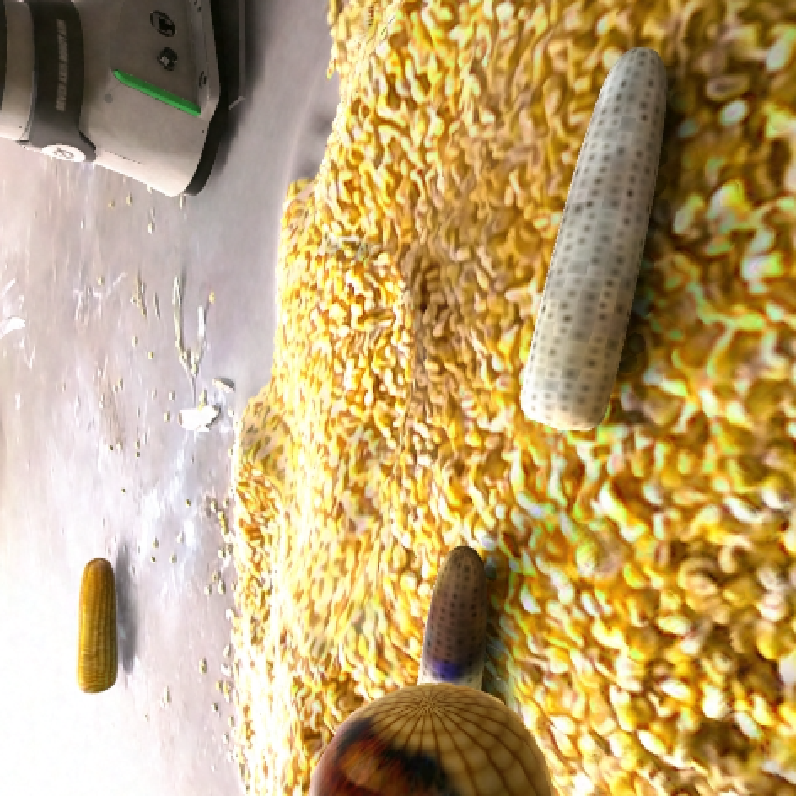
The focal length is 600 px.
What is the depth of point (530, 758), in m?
0.10
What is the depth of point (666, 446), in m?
0.22
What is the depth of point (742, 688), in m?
0.21
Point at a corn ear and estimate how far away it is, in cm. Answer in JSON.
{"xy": [98, 597], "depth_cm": 85.6}
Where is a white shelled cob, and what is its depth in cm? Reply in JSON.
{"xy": [601, 189], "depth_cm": 20.8}
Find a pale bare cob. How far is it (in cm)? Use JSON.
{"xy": [451, 641], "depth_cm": 26.9}
